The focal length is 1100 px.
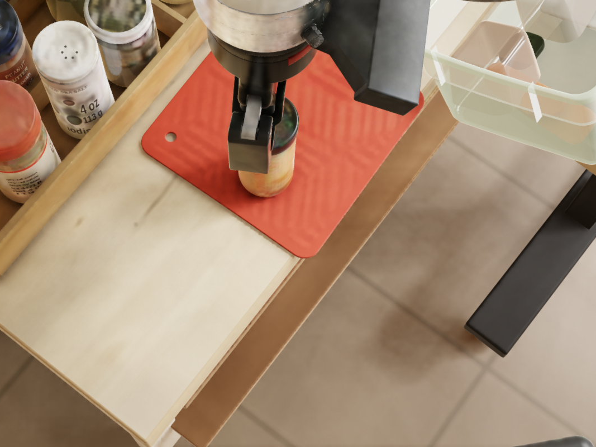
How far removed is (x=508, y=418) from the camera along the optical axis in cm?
177.6

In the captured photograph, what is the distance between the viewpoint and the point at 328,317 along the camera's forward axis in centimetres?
182.4

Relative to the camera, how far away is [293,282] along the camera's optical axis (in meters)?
1.697

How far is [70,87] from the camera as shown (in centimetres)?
84.5

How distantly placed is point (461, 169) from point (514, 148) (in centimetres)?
10.5

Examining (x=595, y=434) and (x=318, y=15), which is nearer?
(x=318, y=15)

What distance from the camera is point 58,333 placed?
2.903 ft

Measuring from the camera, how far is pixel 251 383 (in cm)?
164.2

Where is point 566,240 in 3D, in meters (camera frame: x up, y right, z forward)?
(-0.028, 0.435, 1.777)

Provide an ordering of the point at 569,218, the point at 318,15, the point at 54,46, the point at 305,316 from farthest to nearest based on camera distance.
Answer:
the point at 569,218, the point at 305,316, the point at 54,46, the point at 318,15

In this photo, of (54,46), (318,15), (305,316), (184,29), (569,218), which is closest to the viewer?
(318,15)

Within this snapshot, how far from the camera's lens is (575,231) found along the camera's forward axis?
5.849 feet

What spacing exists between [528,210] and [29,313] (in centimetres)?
118.4

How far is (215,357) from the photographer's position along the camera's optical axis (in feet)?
2.909

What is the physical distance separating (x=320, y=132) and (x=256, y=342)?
0.766 m

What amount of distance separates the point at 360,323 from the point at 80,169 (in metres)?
0.981

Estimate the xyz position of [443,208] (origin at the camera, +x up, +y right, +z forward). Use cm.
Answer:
(2.6, 25.1, 189.5)

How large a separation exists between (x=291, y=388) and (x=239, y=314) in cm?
91.0

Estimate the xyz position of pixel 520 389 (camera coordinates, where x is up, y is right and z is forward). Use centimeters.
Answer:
(-27.0, 36.4, 179.2)

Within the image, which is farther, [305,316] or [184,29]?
[305,316]

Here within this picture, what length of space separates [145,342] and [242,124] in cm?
24.9

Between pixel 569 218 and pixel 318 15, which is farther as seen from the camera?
pixel 569 218

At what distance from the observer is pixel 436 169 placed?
1.919 m
